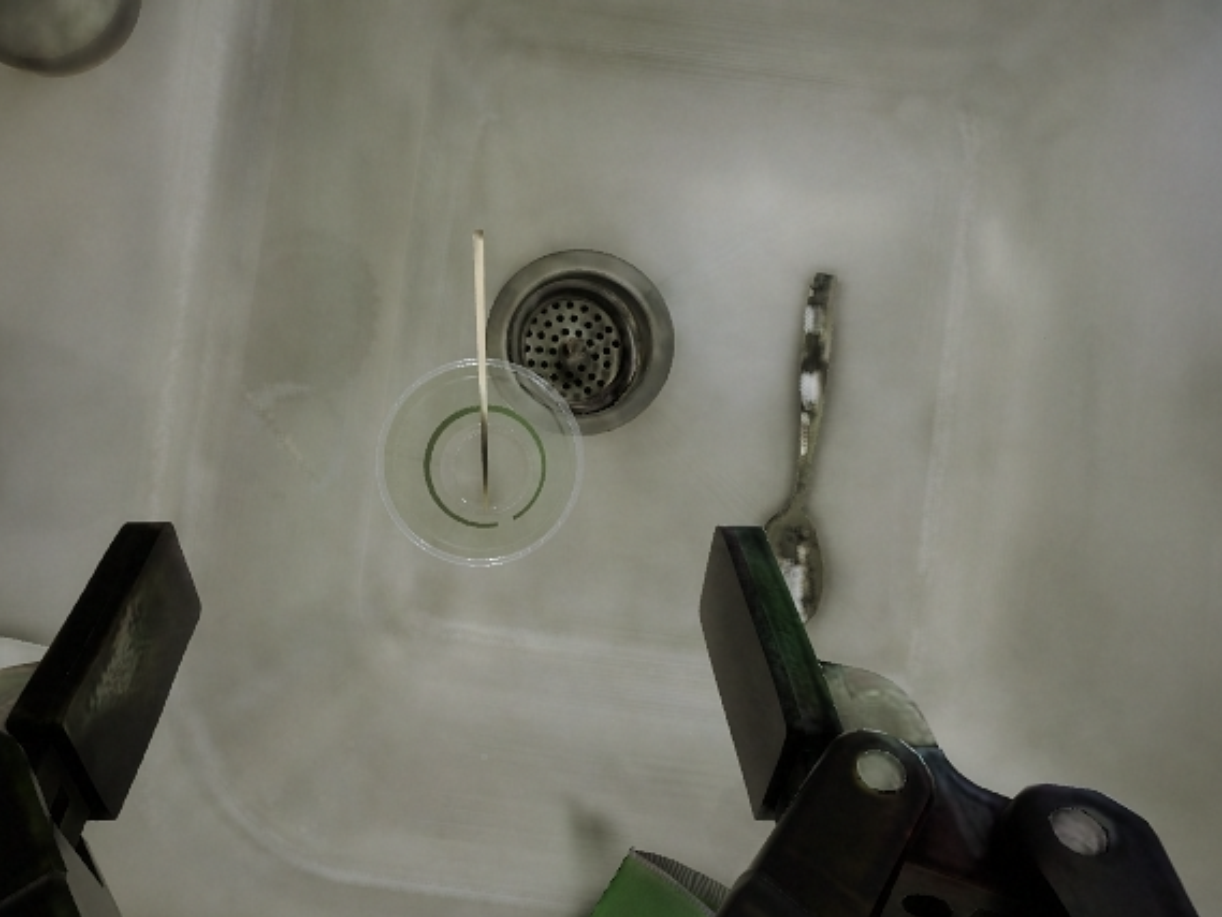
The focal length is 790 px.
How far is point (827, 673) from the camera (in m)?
0.10
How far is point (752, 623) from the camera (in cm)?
10.6
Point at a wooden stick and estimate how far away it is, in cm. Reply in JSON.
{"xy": [479, 329], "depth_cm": 33.3}
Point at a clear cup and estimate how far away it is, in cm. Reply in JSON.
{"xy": [516, 522], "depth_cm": 41.4}
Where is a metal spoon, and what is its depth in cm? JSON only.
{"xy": [806, 561], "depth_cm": 46.0}
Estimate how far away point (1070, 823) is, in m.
0.08
